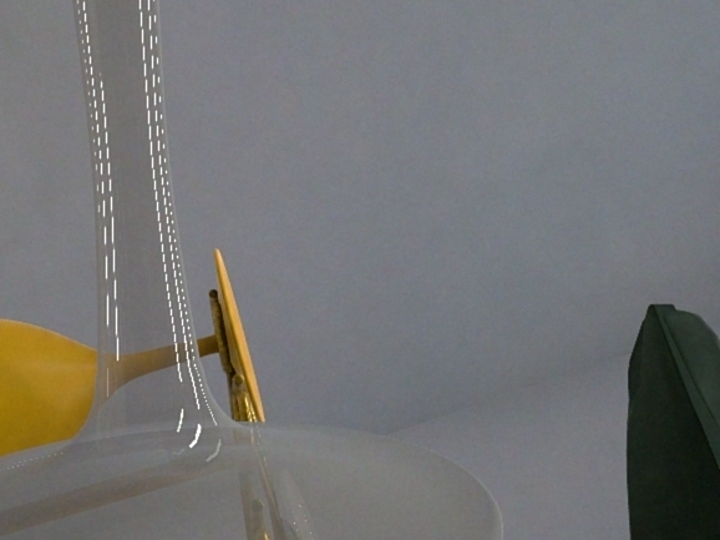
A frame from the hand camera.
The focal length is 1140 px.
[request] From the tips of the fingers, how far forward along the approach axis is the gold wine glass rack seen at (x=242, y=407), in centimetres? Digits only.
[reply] 16.6
